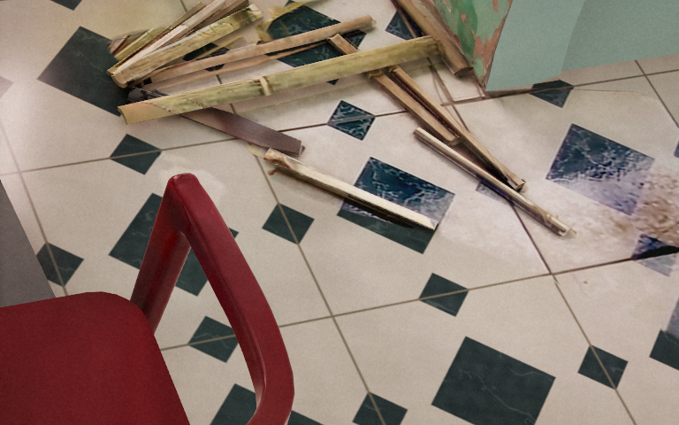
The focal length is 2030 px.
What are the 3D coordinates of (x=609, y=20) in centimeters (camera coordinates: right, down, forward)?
(37.0, -26.2, 277.5)

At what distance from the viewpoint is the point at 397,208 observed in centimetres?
257.6

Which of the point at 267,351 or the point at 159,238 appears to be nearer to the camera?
the point at 267,351

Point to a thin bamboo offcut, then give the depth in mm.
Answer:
(556,227), 2608 mm

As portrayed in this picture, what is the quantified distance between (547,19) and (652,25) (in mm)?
193

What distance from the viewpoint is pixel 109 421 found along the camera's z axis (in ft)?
6.39

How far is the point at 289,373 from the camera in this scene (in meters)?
1.78

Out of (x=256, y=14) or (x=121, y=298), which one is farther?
(x=256, y=14)

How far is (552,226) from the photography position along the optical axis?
261.0 cm

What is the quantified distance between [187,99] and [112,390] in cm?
71.1

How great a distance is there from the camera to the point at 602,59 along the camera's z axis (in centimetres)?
283.8

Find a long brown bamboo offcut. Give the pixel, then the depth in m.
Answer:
(427, 119), 2.694 m

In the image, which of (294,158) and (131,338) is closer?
(131,338)

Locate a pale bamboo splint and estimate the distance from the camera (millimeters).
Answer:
(329, 181), 2583 millimeters

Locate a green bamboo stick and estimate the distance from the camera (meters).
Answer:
(338, 63), 2.709 meters

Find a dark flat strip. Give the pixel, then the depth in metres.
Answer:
[234, 121], 2.623 metres

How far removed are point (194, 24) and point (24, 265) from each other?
0.51 metres

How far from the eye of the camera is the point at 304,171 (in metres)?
2.59

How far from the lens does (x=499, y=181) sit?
104.04 inches

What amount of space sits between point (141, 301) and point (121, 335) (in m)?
0.06

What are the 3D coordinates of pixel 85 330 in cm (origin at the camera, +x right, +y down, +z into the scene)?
(-25.2, 11.7, 201.2)

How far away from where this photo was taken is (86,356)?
1.99 meters
